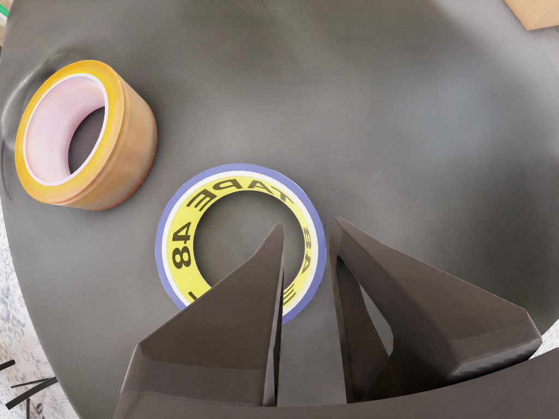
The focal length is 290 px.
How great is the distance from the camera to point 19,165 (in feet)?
0.47

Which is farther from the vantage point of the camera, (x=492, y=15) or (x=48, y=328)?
(x=492, y=15)

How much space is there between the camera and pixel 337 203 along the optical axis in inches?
7.61

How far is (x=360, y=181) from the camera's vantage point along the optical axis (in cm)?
19.5

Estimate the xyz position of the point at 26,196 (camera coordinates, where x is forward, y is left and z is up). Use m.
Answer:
(0.195, 0.233, 0.012)

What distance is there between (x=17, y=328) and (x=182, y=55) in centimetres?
148.4

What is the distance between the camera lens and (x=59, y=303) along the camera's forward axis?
187mm

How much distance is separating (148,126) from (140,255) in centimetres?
9.1

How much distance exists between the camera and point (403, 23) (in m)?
0.21

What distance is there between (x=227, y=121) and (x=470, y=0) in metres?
0.30

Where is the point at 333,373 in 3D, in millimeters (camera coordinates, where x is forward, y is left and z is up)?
(183, -39, -118)

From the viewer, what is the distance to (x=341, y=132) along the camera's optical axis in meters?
0.20

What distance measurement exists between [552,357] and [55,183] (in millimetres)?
218

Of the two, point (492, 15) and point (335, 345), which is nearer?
point (335, 345)

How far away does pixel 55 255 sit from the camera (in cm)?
19.1

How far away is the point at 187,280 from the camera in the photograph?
0.16 metres
